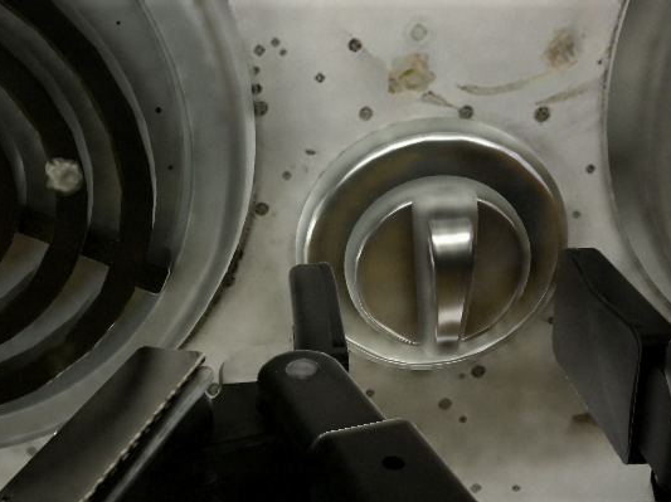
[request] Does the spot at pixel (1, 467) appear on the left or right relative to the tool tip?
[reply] Left.
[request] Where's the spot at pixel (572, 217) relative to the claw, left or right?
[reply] Right.
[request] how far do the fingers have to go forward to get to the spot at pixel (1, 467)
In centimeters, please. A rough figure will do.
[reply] Approx. 2cm.
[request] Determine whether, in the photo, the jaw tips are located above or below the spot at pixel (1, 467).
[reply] Above.
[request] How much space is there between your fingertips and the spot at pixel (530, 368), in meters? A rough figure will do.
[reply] Approx. 0.04m.
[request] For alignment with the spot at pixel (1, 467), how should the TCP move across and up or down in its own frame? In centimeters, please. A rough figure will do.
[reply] Left: 9cm / down: 5cm.
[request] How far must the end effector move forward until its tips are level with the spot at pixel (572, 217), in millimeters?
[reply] Approx. 17mm.
